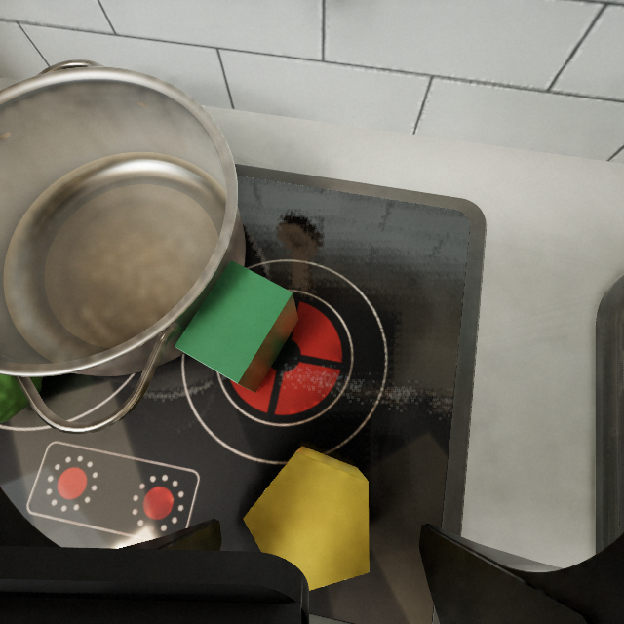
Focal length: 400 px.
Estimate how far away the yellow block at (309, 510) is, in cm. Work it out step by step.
True size ≈ 3.6 cm
Opposite edges: (272, 480), (369, 558)
Size in the image = √((369 − 272)² + (558 − 480)²) = 124 px
Distance from the camera = focal length × true size / size in the image = 400 × 3.6 / 124 = 11.6 cm
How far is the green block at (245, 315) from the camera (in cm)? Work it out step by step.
True size ≈ 3.7 cm
Opposite edges: (214, 370), (267, 279)
Size in the image = √((267 − 214)² + (370 − 279)²) = 105 px
Distance from the camera = focal length × true size / size in the image = 400 × 3.7 / 105 = 14.1 cm
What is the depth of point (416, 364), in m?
0.173
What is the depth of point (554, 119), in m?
0.185
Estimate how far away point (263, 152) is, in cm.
20.9
